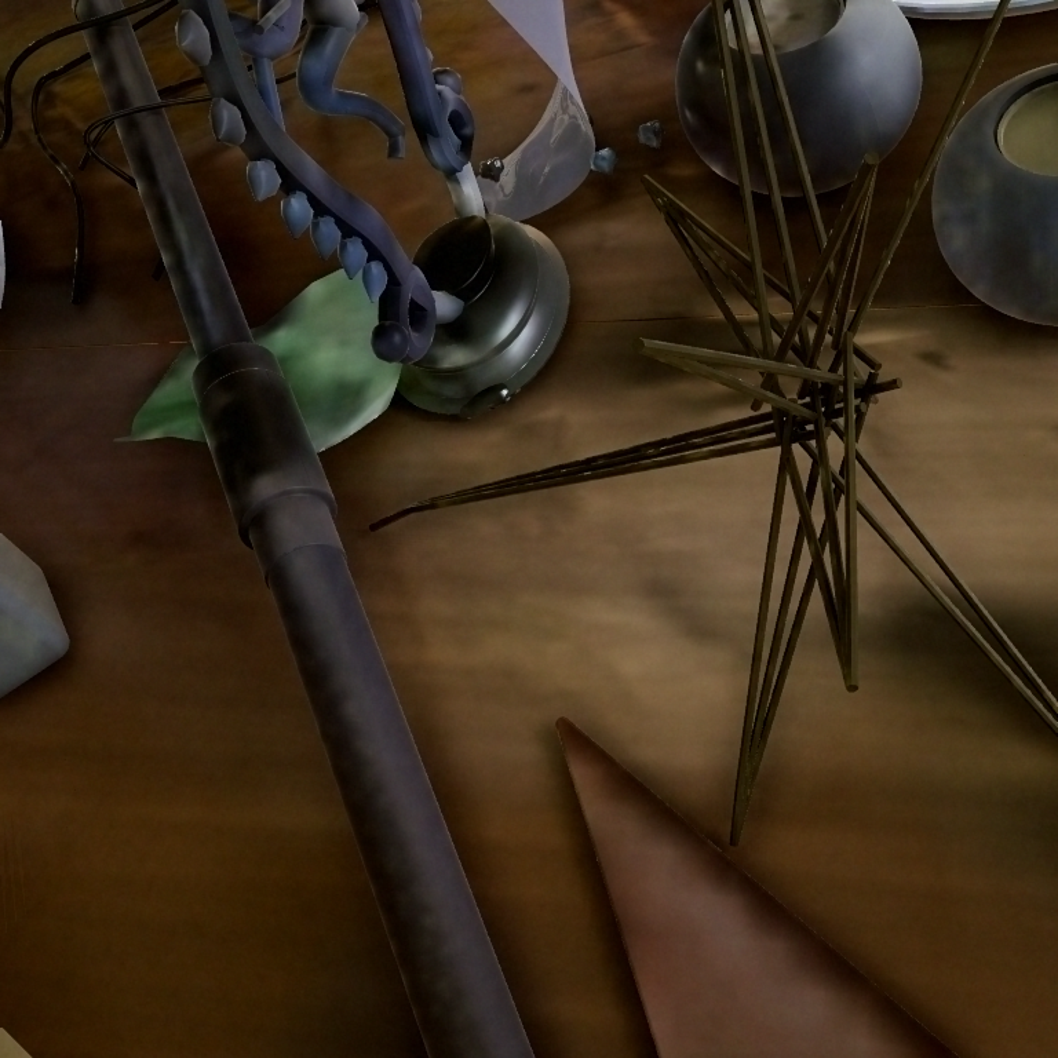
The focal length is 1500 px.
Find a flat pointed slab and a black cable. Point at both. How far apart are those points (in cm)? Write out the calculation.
Flat pointed slab: pixel (652, 863), depth ≈ 37.8 cm
Black cable: pixel (40, 80), depth ≈ 67.8 cm
Gap across the image ≈ 38.3 cm
Depth gap = 67.8 - 37.8 = 30.0 cm
Straight-line distance = sqrt(gap across the image^2 + depth gap^2) = sqrt(38.3^2 + 30.0^2) = 48.7 cm
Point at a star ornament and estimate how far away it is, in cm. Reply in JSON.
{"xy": [692, 357], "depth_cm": 25.3}
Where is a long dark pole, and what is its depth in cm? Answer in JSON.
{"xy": [444, 998], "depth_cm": 34.9}
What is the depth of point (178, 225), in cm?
51.6
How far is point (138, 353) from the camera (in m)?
0.557
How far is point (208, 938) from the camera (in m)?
0.413
